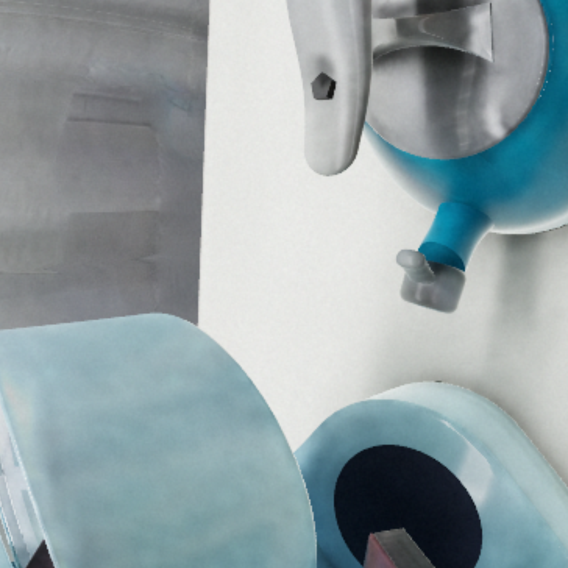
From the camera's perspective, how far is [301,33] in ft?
0.282

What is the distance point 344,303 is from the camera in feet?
0.829

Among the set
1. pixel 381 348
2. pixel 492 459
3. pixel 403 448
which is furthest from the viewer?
pixel 381 348

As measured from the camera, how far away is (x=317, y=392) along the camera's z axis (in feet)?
0.904

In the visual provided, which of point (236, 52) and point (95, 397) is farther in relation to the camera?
point (236, 52)

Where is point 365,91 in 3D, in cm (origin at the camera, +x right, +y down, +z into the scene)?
(1.8, -3.9, 8.5)

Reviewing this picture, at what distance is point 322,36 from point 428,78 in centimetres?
4.7

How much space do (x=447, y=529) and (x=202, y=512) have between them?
0.140m

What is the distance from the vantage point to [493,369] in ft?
0.628

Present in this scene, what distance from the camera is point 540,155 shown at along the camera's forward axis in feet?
0.365

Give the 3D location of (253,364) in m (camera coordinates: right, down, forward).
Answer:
(-0.021, 0.058, 0.318)

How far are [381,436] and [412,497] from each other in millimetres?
31

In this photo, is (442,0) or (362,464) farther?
(362,464)

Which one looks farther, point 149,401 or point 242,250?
point 242,250

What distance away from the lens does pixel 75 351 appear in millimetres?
87

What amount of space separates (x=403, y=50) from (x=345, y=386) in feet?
0.622

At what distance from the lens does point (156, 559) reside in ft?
0.209

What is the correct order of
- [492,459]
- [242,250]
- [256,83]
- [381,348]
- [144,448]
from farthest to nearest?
[242,250] > [256,83] > [381,348] > [492,459] > [144,448]

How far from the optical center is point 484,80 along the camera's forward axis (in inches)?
4.09

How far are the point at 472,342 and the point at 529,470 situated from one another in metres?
0.066

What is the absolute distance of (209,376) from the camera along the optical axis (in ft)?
0.312

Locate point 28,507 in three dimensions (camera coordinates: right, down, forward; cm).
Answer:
(-9.0, 8.5, 13.2)

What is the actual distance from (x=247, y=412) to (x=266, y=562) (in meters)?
0.032
